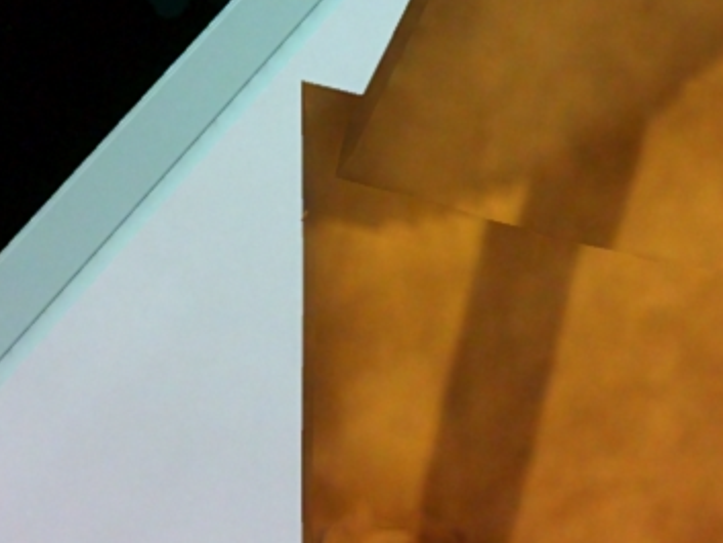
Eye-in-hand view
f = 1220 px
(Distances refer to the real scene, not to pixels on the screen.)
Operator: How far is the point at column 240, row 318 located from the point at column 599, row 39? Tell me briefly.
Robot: 15.9 inches or so.
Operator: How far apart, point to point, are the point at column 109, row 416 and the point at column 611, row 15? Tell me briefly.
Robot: Roughly 15.9 inches in a straight line.
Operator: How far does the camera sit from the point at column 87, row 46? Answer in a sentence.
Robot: It's about 20.1 inches away.
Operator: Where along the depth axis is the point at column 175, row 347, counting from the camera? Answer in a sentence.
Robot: It's roughly 18.8 inches from the lens.
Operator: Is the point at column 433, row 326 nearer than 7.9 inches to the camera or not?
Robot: yep
